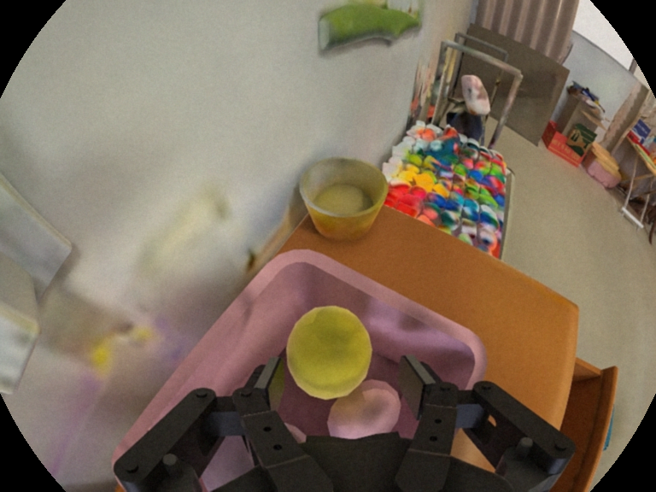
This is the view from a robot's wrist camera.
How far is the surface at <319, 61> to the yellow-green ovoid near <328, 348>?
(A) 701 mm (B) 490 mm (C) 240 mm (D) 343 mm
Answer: (C) 240 mm
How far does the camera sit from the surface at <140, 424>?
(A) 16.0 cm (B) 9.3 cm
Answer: (B) 9.3 cm
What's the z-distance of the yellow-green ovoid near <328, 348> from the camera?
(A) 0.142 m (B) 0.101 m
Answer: (B) 0.101 m
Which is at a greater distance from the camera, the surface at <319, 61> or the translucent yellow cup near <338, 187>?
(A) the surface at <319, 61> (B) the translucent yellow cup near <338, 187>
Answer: (B) the translucent yellow cup near <338, 187>
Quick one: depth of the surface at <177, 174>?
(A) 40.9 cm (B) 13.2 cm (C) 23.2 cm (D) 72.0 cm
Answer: (B) 13.2 cm
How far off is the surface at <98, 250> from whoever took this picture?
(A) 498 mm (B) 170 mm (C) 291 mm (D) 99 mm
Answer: (D) 99 mm
